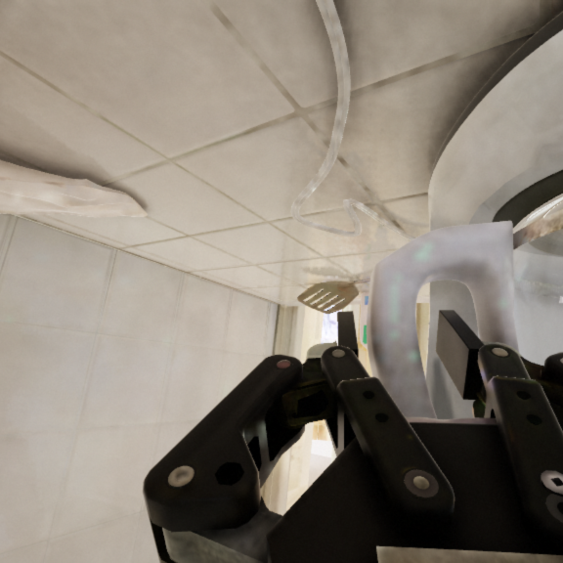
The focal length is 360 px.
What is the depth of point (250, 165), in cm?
25.4
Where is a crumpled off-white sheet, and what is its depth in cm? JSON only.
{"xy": [49, 194], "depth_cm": 27.8}
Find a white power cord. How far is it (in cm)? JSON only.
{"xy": [324, 11], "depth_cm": 13.1}
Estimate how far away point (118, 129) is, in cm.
22.6
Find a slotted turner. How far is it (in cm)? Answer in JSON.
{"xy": [348, 287], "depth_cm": 54.7}
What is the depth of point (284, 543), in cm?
6.5
